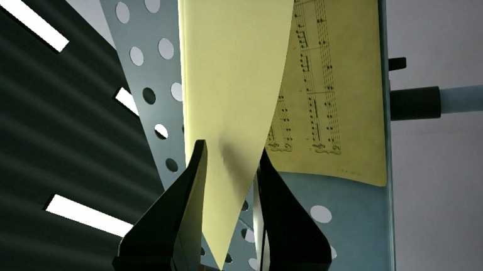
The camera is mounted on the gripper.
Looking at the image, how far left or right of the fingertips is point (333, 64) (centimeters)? Right 7.1 centimeters.
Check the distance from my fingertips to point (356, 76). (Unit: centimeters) ~9.9 centimeters.
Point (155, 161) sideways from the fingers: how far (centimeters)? Left 10.0 centimeters.
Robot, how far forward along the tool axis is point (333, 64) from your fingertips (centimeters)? ~4.9 centimeters.
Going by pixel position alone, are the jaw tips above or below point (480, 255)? Above.
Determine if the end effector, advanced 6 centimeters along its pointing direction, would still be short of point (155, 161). Yes.
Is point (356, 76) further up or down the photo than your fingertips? Up.
